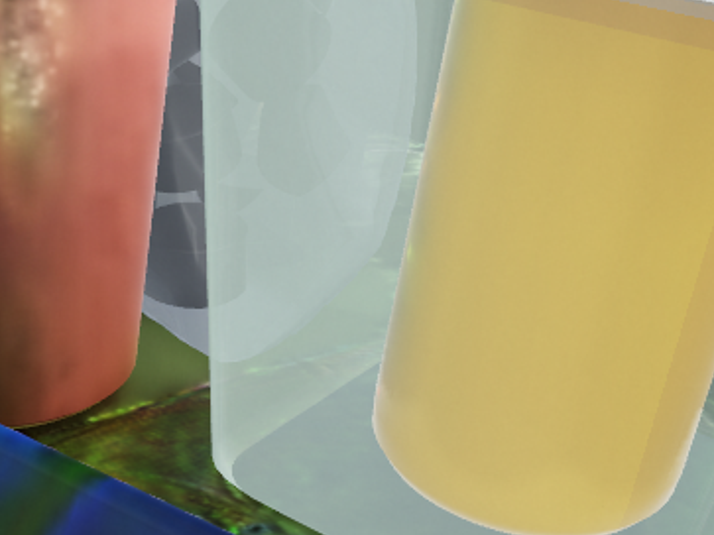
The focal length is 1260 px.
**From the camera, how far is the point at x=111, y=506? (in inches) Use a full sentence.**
The distance from the camera to the point at x=111, y=506 comes out to 7.7 inches.

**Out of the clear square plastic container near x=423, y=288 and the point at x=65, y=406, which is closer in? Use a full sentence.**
Between the clear square plastic container near x=423, y=288 and the point at x=65, y=406, the one that comes first in depth is the clear square plastic container near x=423, y=288.

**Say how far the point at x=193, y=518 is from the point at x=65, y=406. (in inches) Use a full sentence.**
The straight-line distance between the point at x=193, y=518 and the point at x=65, y=406 is 3.1 inches.

